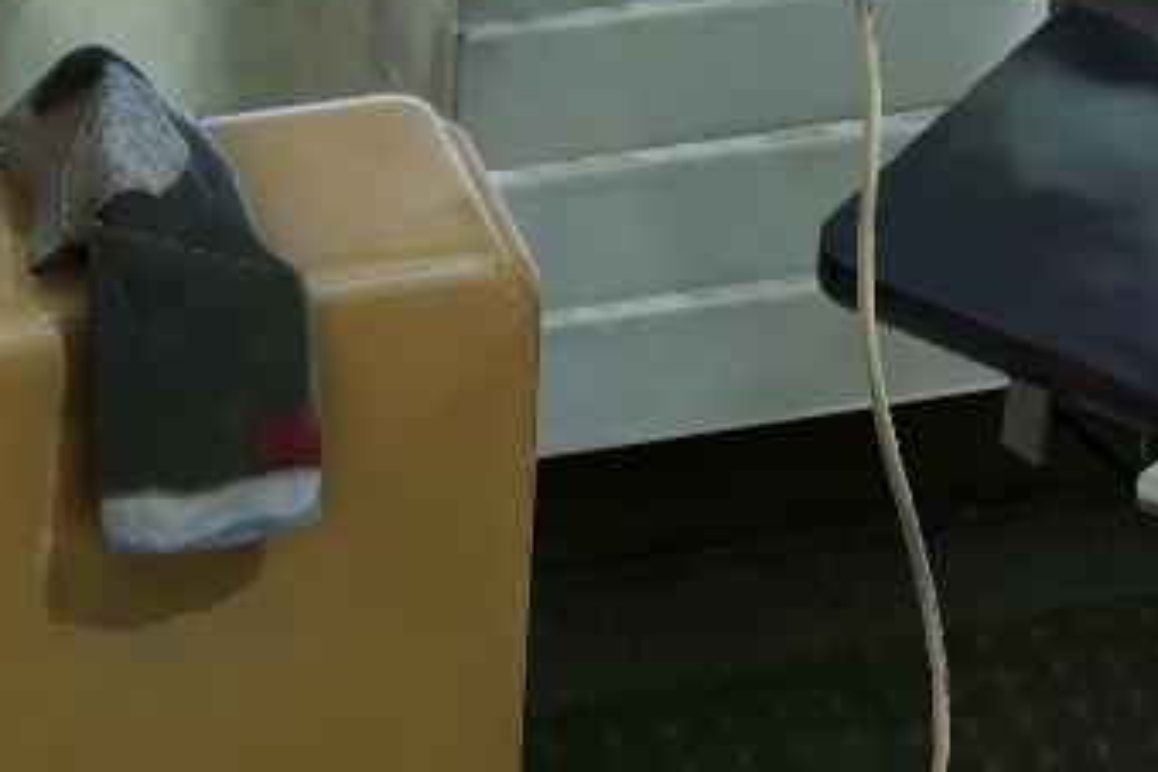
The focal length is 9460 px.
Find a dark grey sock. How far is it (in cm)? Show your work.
Pixel: (169, 339)
Endpoints: (91, 44), (243, 543)
Apparent size = √((243 − 91)² + (543 − 44)²) = 522 px
Physical size ≈ 16.8 cm
Distance = focal length × physical size ÷ apparent size = 9460 × 16.8 ÷ 522 = 304.5 cm
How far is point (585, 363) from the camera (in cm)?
381.9
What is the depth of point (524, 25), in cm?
371.8
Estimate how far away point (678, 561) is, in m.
4.043
